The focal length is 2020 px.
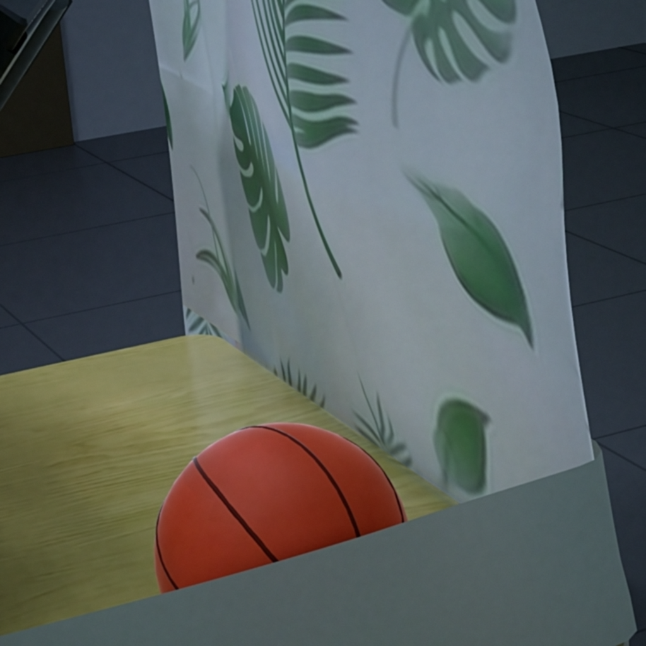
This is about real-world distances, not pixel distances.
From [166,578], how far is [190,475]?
0.05m

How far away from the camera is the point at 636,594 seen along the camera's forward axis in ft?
9.01

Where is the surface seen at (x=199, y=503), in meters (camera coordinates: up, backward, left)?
(-0.088, -0.987, 0.060)

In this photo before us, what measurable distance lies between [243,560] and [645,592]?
73.35 inches

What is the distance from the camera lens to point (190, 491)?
99.7cm

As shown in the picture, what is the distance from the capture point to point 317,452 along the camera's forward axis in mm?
996

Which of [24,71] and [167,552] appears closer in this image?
[167,552]

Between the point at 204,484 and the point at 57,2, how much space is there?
408mm

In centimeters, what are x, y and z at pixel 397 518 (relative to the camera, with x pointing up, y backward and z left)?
(-9.7, -100.5, -3.7)

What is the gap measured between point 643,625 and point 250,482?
69.74 inches

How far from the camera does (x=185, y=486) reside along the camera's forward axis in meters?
1.00

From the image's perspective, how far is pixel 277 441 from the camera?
100.0 cm

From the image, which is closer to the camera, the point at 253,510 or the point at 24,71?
the point at 253,510

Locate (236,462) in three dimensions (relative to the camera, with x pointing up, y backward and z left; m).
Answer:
(-0.069, -0.992, 0.043)

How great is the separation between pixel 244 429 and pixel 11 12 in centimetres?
29.7

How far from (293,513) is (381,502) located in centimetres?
5.1

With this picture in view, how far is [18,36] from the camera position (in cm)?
115.5

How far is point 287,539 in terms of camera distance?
96.7 centimetres

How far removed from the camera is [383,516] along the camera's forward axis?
3.261 feet

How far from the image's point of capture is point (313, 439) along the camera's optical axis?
100.6cm
